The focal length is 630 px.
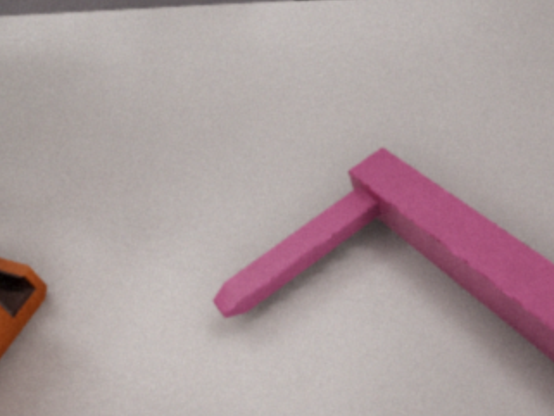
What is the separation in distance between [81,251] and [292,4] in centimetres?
10.9

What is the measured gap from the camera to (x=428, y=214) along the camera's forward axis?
0.390 feet

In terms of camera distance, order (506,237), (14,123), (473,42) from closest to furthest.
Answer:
(506,237)
(473,42)
(14,123)

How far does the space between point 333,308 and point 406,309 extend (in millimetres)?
14

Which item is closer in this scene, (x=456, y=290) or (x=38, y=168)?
(x=456, y=290)

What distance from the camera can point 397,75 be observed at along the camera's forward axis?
6.58 inches

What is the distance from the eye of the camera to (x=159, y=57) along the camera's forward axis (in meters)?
0.21

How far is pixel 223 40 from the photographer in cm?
20.7

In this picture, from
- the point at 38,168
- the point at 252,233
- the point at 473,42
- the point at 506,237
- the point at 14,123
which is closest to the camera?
the point at 506,237

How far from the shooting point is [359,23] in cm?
19.0

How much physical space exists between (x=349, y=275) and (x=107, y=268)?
59 mm

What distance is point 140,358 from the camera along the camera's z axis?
0.13 metres

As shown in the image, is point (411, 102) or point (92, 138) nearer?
point (411, 102)

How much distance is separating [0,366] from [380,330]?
0.08m

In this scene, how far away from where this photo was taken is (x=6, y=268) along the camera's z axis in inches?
5.76

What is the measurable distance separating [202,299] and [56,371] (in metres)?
0.03

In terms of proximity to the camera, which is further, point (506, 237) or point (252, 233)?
point (252, 233)

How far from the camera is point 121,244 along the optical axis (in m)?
0.15

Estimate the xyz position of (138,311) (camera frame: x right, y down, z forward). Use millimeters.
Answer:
(-30, 22, 138)

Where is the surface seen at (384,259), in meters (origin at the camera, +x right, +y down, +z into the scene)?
(0.022, 0.010, 0.128)

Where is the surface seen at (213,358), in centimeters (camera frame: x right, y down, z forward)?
(-1.2, 2.9, 12.5)

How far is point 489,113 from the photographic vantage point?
5.80 inches

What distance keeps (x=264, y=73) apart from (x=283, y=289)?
0.08 meters
